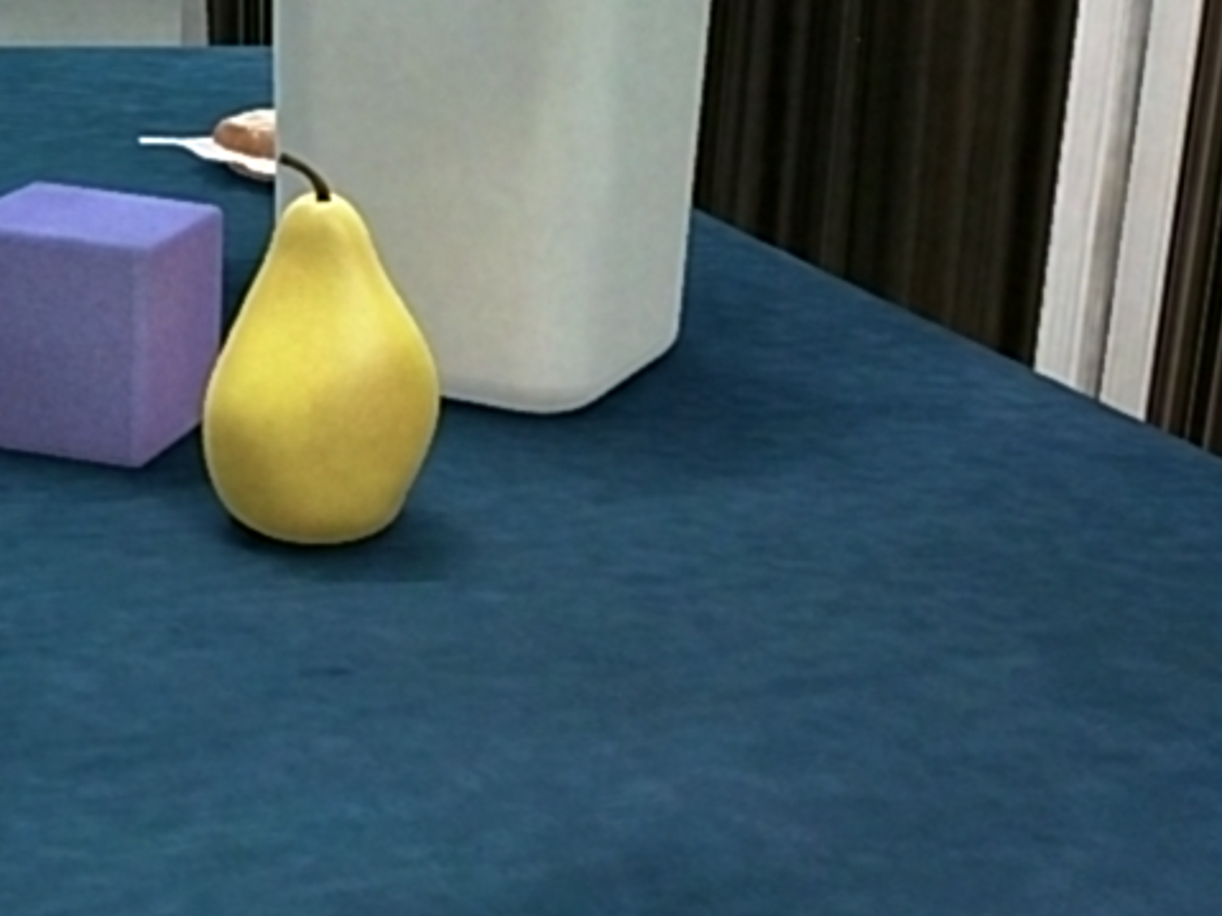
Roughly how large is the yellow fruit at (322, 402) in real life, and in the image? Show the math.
True span ≈ 9.6 cm
Opposite edges: (281, 537), (372, 244)
Span in pixels = √((372 - 281)² + (537 - 244)²) = 307 px
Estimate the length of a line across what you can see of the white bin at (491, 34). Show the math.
True span ≈ 16.4 cm
Opposite edges: (273, 26), (704, 68)
Span in pixels = √((704 - 273)² + (68 - 26)²) = 433 px
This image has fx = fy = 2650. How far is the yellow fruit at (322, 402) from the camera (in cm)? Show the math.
Depth = focal length × true span / span in pixels = 2650 × 9.6 / 307 = 82.9 cm
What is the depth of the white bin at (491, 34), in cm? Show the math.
Depth = focal length × true span / span in pixels = 2650 × 16.4 / 433 = 100.4 cm
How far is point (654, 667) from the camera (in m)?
0.77
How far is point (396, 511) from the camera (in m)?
0.84
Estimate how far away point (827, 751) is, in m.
0.72
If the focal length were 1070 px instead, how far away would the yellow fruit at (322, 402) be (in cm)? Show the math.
Depth = focal length × true span / span in pixels = 1070 × 9.6 / 307 = 33.5 cm
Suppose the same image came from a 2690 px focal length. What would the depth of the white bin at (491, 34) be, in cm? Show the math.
Depth = focal length × true span / span in pixels = 2690 × 16.4 / 433 = 101.9 cm
